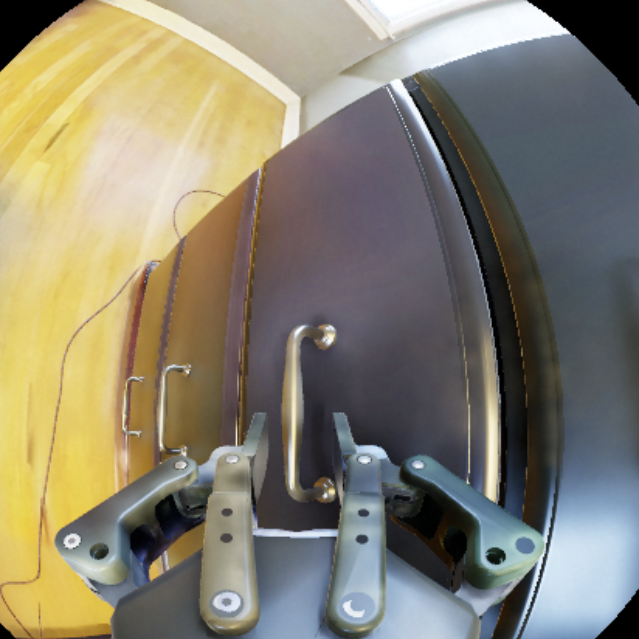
### how far the spot at pixel [213, 326] from gripper fingers
Reply in plain English.
My estimate: 7.4 inches.

### Please say distance from gripper finger tip until the spot at pixel [346, 405]. Reply in plain English.
1.4 inches.

### For the spot at pixel [309, 264], give the up-or-down offset from the gripper's boresight in the wrist image. Reply in plain English.
Offset is 3.3 inches up.

